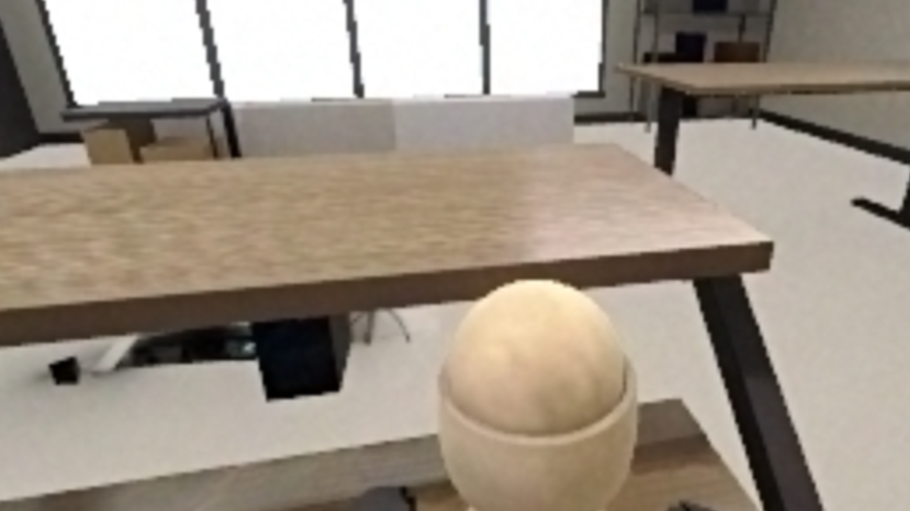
the wooden ball width, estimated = 0.039 metres
